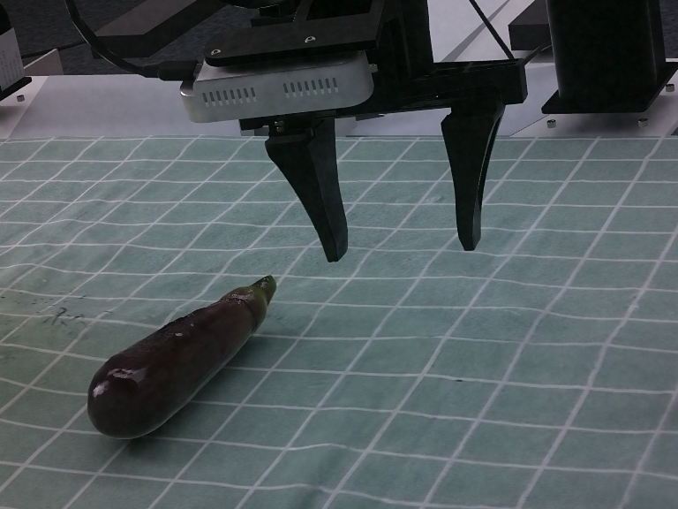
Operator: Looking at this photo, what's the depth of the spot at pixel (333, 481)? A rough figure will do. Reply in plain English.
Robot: The range from the camera to the spot at pixel (333, 481) is 86 cm.
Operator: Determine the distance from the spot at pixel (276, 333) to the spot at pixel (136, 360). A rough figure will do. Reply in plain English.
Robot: The segment joining the spot at pixel (276, 333) and the spot at pixel (136, 360) has a length of 12 cm.
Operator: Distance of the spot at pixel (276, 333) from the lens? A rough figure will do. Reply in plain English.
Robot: Along the camera's viewing axis, the spot at pixel (276, 333) is 103 cm out.
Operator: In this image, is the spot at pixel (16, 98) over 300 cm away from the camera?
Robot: No
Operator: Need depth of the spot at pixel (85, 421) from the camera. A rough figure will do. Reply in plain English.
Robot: The range from the camera to the spot at pixel (85, 421) is 97 cm.
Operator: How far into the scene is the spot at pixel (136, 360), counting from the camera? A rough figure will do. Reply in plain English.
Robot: The spot at pixel (136, 360) has a depth from the camera of 92 cm.
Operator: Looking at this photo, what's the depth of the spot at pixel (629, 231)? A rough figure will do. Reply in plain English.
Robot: The picture puts the spot at pixel (629, 231) at a depth of 108 cm.
